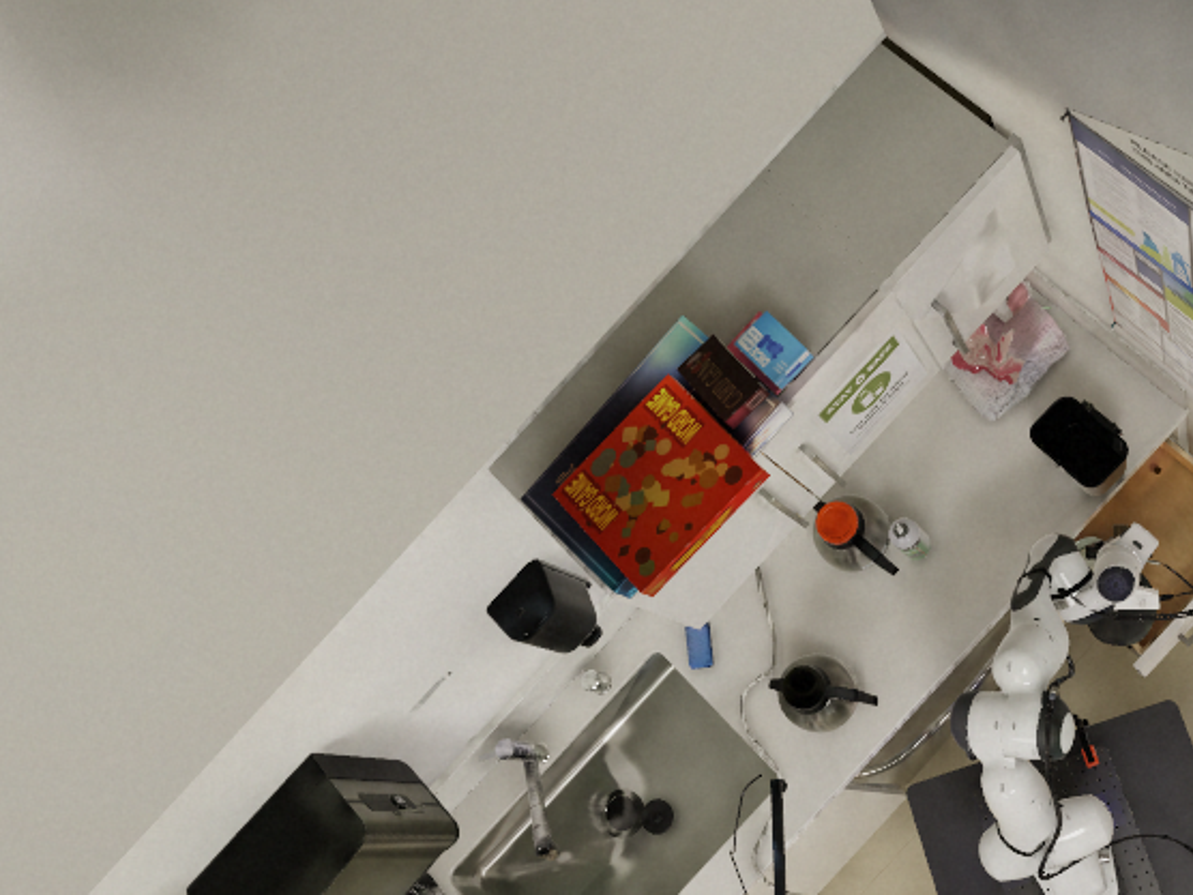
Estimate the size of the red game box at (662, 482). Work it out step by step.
Physical span ≈ 27.1 cm
Edges: (598, 547), (720, 425)
Apparent span = sqrt((720 - 598)^2 + (547 - 425)^2) = 173 px
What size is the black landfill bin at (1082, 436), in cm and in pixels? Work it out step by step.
Physical span ≈ 21.6 cm
Edges: (1045, 409), (1121, 476)
Apparent span = sqrt((1121 - 1045)^2 + (476 - 409)^2) = 101 px
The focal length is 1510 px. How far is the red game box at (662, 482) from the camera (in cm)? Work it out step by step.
Distance = focal length * physical span / apparent span = 1510 * 27.1 / 173 = 236.5 cm
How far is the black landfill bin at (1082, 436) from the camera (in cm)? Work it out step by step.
Distance = focal length * physical span / apparent span = 1510 * 21.6 / 101 = 322.9 cm
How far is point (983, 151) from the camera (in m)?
2.498
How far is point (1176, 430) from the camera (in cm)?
338.4
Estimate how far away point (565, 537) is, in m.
2.445
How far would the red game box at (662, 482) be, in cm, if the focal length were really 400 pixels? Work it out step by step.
Distance = focal length * physical span / apparent span = 400 * 27.1 / 173 = 62.7 cm
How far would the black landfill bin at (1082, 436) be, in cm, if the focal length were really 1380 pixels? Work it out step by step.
Distance = focal length * physical span / apparent span = 1380 * 21.6 / 101 = 295.1 cm
